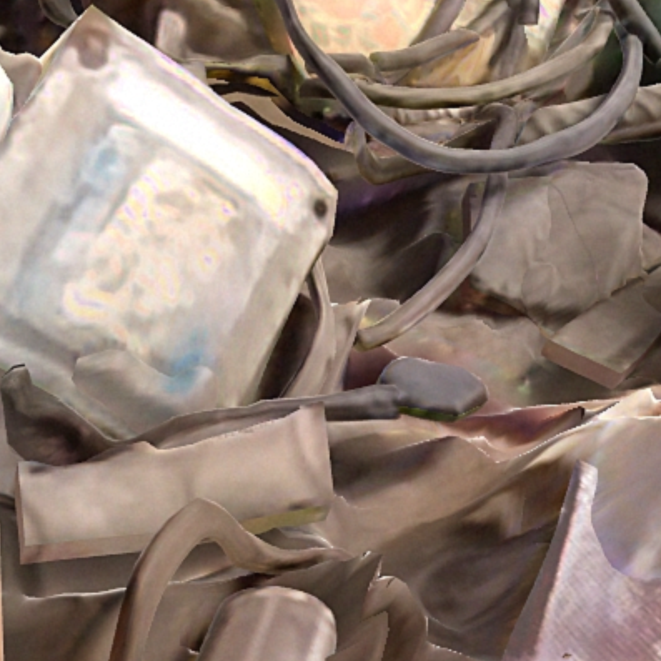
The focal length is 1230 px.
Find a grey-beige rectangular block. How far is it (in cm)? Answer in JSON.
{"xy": [292, 483], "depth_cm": 37.3}
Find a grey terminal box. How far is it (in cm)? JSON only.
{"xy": [154, 210], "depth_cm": 37.2}
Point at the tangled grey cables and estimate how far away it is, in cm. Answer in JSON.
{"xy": [488, 105], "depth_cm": 54.7}
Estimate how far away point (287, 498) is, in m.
0.371
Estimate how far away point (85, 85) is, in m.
0.367
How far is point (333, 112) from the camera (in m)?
0.510
